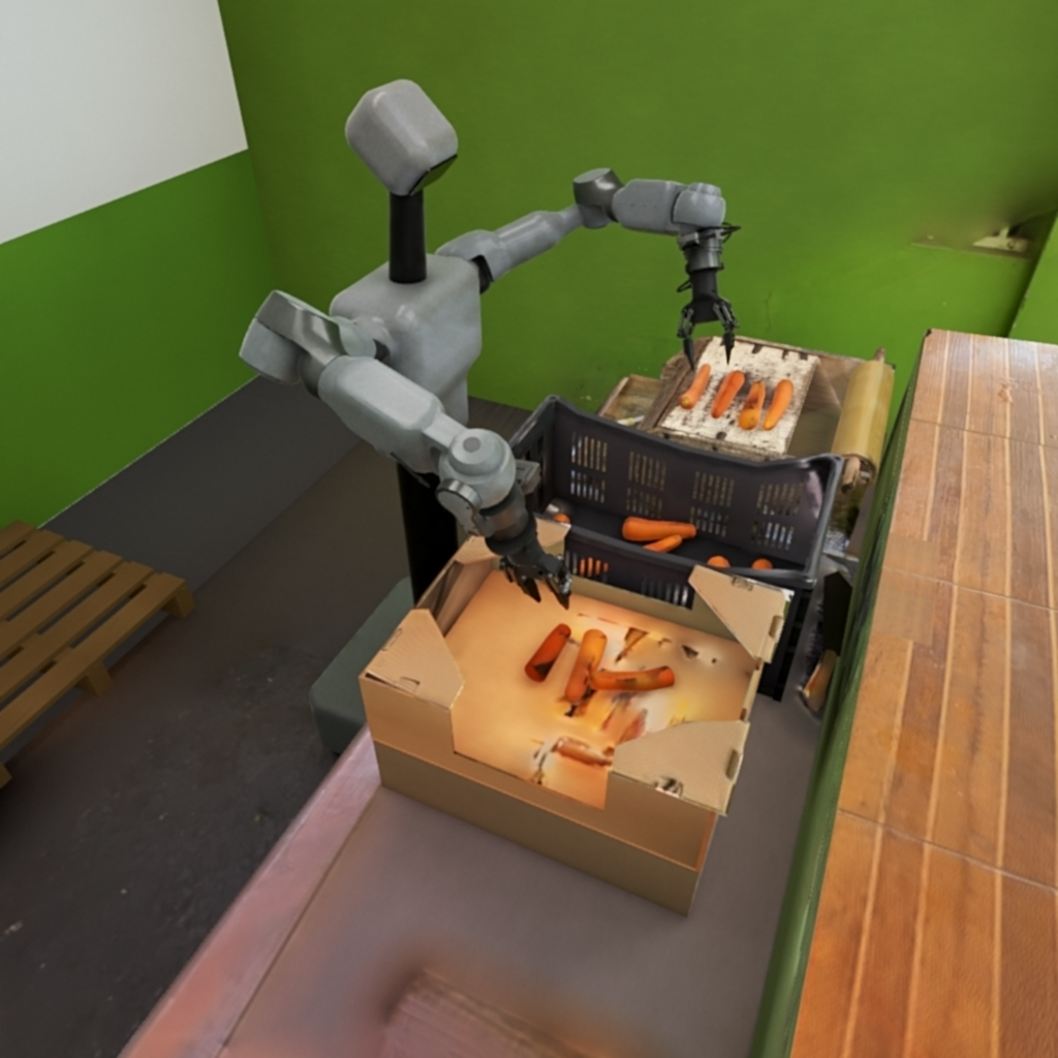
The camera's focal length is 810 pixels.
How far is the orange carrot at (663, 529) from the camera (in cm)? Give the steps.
Actual size ≈ 14.4 cm
Endpoints: (623, 529), (695, 529)
Size in the image = 695 - 623 = 72 px
Distance from the camera = focal length * actual size / size in the image = 810 * 14.4 / 72 = 162.0 cm
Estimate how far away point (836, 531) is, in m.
1.61
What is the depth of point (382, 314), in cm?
148.4
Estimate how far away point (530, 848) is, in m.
1.15
